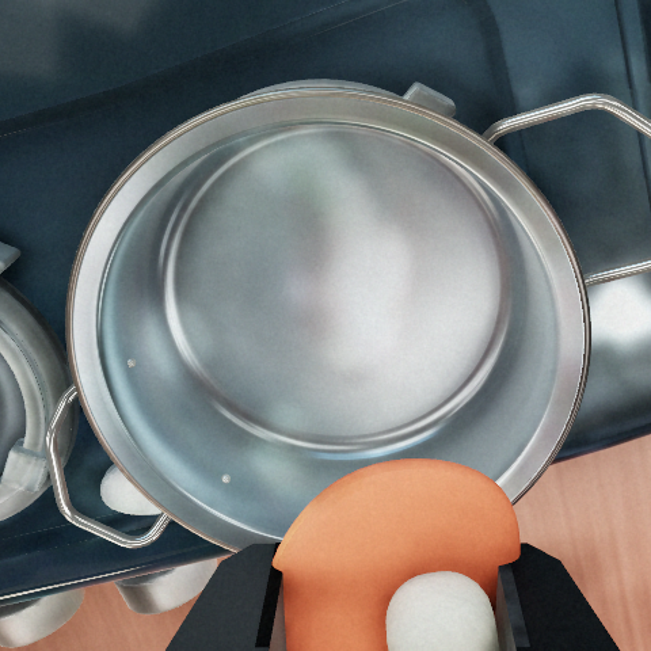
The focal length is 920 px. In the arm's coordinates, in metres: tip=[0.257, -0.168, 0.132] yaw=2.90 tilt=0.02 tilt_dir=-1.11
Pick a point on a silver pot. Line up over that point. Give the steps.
Silver pot: pixel (288, 224)
Going straight down, the gripper lands at: (391, 409)
Offset right in the picture: about -0.022 m
Offset up in the picture: about 0.045 m
Picture right, in the arm's axes = (cos(yaw), sin(yaw)) = (cos(2.90), sin(2.90)) = (-0.971, 0.239)
Picture up, in the arm's axes = (-sin(yaw), cos(yaw)) = (-0.239, -0.971)
Move = offset right * picture right + offset up * picture up = -0.022 * (-0.971, 0.239) + 0.045 * (-0.239, -0.971) = (0.011, -0.049) m
Target = tip + move = (0.257, -0.168) + (0.011, -0.049) = (0.268, -0.217) m
Length of the move = sqrt(0.011^2 + (-0.049)^2) = 0.050 m
Lined up before the move (within 0.02 m)? 0.050 >= 0.02, so no
